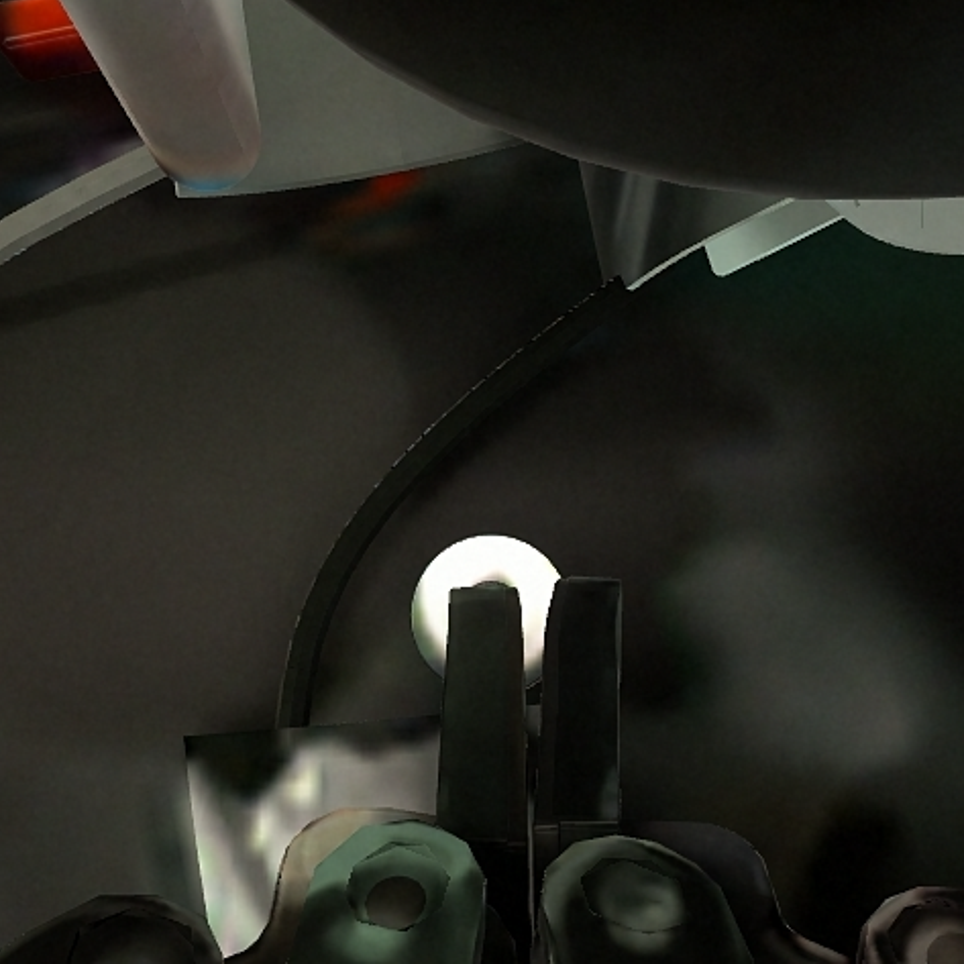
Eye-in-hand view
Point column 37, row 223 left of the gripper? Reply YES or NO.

YES

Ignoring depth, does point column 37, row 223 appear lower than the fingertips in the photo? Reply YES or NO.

NO

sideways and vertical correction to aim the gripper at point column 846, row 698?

44 millimetres to the right, 25 millimetres down

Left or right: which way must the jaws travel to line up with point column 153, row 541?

Left

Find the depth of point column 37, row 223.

150 millimetres

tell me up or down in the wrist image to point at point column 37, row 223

Up

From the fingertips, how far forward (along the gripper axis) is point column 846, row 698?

28 millimetres

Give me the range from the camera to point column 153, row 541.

161 millimetres

